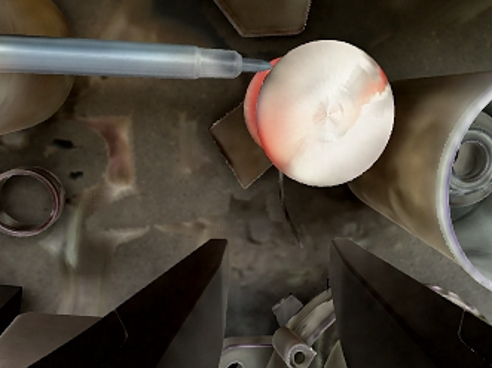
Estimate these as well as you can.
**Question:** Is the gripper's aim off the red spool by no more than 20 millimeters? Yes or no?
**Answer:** No

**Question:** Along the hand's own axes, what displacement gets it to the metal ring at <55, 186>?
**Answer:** Left 110 millimeters; down 21 millimeters; forward 105 millimeters

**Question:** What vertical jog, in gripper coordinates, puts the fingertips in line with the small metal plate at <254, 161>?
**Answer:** Down 13 millimeters

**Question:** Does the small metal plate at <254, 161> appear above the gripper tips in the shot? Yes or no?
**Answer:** Yes

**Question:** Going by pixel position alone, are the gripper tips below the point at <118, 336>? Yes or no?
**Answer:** No

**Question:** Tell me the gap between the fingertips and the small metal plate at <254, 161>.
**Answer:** 124 millimeters

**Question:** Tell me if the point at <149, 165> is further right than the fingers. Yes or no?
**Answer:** No

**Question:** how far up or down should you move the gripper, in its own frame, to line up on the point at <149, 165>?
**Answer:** Down 15 millimeters

